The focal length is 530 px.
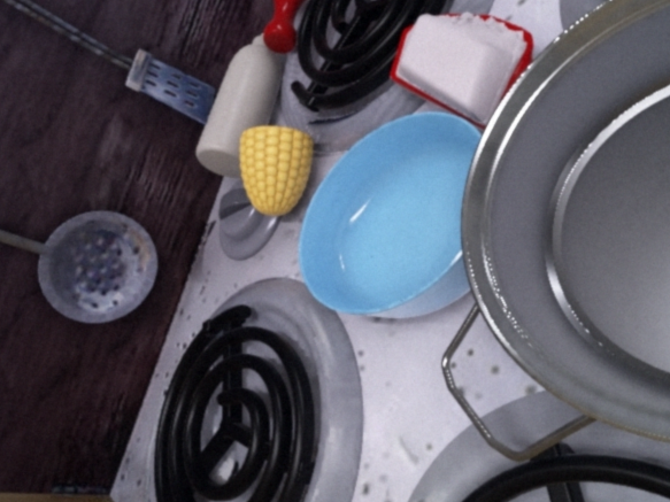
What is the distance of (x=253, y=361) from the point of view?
0.714ft

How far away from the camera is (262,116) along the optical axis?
28.2 centimetres

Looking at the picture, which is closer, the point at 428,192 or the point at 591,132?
the point at 591,132

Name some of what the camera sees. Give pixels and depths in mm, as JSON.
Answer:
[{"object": "silver ladle", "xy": [110, 245], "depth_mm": 273}, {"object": "slotted spatula", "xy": [155, 71], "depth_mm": 276}]

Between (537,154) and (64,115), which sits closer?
(537,154)

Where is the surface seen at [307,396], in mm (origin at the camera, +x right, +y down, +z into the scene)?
(-10, 54, 194)

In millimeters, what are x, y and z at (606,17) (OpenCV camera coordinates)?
(65, -56, 128)

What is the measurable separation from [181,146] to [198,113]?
0.100ft

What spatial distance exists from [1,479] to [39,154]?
161 mm

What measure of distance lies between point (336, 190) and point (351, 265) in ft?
0.10

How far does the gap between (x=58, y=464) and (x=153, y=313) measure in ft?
0.30

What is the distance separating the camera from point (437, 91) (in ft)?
0.58

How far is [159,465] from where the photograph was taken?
243 millimetres

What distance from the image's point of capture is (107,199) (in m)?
0.28

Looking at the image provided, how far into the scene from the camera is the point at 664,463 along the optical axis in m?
0.12

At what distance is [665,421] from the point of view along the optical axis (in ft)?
0.33

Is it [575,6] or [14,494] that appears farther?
[14,494]

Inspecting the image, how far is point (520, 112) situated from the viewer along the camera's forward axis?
0.14 meters
